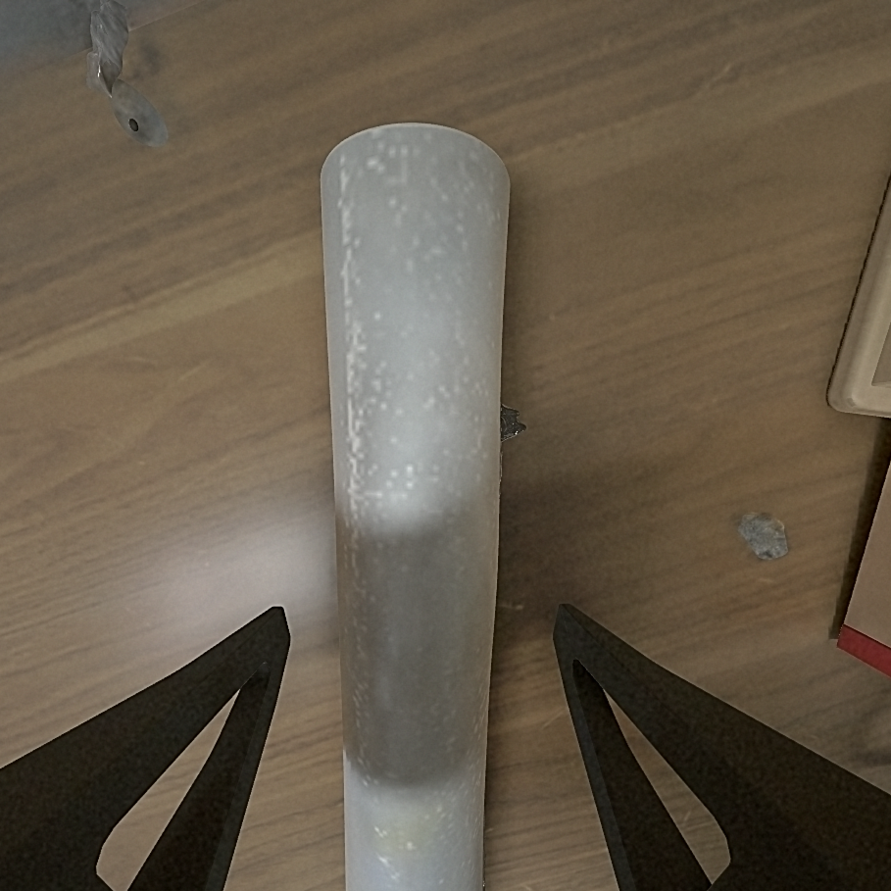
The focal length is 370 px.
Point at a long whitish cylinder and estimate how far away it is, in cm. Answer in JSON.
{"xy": [425, 650], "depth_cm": 8.8}
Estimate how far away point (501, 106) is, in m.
0.108
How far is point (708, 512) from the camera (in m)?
0.131
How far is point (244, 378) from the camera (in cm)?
12.0
